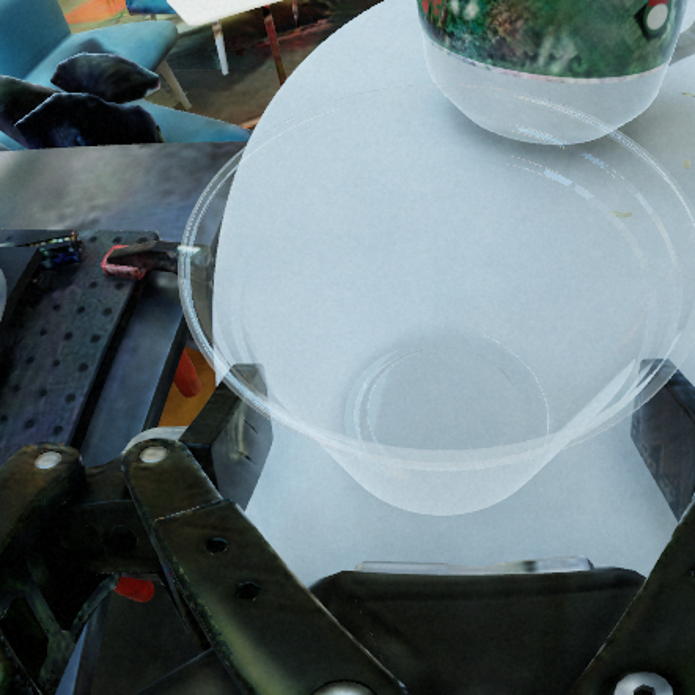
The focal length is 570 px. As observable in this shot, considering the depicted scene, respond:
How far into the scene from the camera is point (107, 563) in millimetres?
91

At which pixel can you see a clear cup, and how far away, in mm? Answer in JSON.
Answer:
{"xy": [316, 282], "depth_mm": 144}

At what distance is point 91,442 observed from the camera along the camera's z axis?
35.7 centimetres

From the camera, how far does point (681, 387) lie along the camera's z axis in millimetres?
104

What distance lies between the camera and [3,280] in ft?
1.29

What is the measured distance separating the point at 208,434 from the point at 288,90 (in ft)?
0.75

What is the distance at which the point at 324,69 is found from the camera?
286 mm

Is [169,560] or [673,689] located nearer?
[673,689]

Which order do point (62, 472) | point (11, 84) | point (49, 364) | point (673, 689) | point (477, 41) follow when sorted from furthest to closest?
point (11, 84) → point (49, 364) → point (477, 41) → point (62, 472) → point (673, 689)

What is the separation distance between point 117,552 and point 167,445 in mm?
22

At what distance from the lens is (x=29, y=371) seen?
379 mm

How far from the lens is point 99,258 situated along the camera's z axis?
44.5 centimetres

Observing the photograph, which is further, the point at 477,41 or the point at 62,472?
the point at 477,41

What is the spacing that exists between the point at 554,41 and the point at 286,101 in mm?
146

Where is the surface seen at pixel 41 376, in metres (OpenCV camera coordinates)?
(-0.219, 0.030, 0.376)

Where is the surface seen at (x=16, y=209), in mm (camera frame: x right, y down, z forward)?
(-350, -124, 523)

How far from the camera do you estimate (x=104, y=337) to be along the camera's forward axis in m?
0.39

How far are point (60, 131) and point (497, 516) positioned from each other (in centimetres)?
125.2
